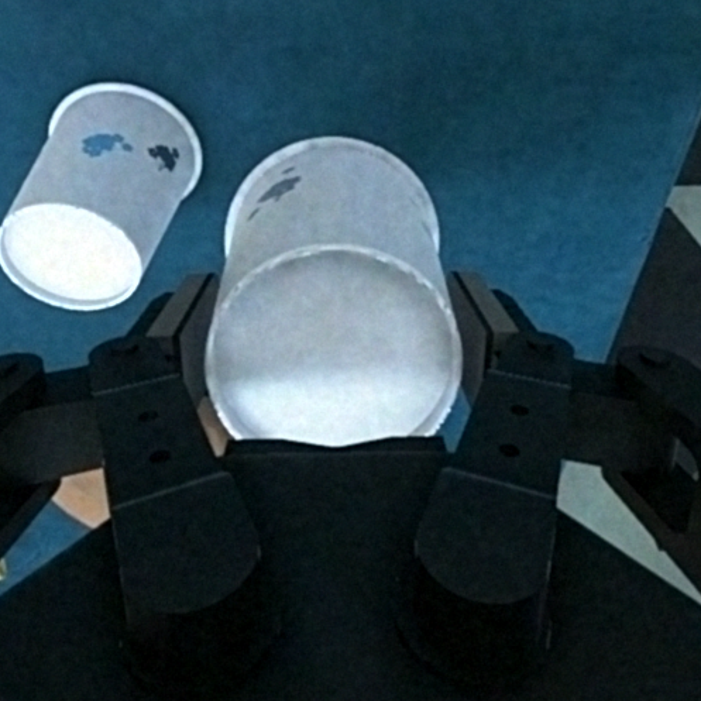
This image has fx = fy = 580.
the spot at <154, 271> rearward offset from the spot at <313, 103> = 0.079 m
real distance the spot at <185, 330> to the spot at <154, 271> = 0.245 m
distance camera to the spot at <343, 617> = 0.064 m
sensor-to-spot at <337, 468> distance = 0.082 m
